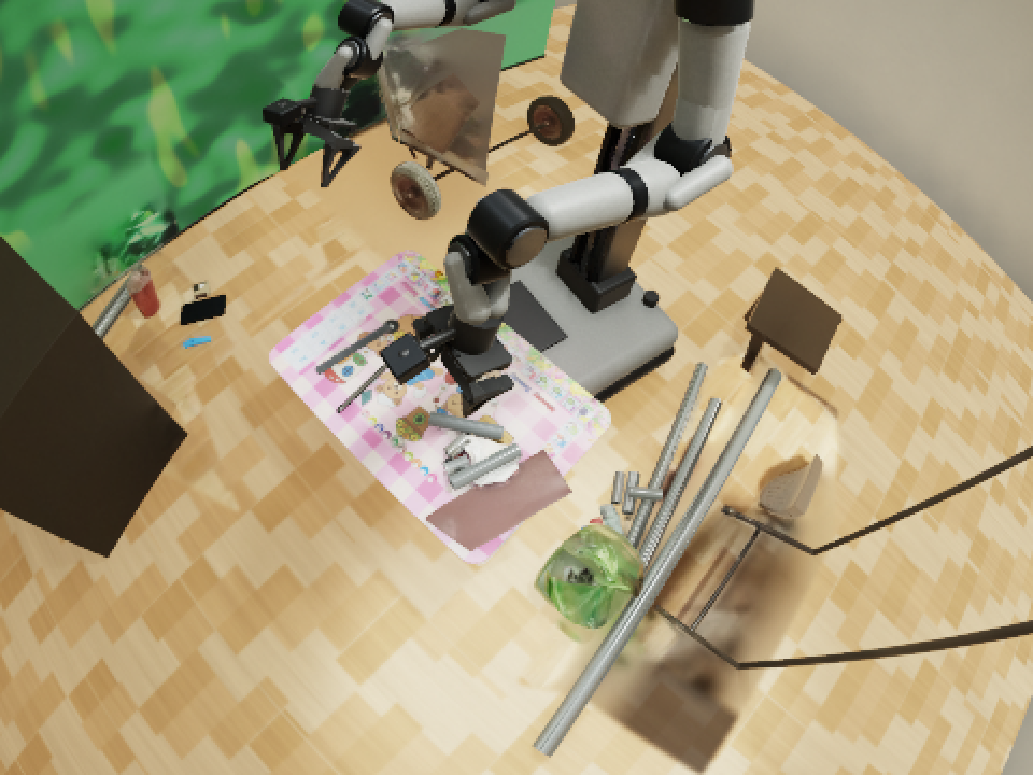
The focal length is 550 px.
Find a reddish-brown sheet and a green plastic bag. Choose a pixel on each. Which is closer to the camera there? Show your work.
Reddish-brown sheet: pixel (539, 485), depth: about 100.4 cm
Green plastic bag: pixel (595, 537), depth: about 115.2 cm
Compare the depths: 100.4 < 115.2
Closer to the camera: reddish-brown sheet
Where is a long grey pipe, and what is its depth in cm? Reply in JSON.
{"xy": [659, 532], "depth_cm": 130.3}
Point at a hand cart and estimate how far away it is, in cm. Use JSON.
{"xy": [416, 65], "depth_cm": 151.4}
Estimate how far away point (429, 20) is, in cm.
65.3
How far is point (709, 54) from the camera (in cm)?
48.6
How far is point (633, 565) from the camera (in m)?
1.196
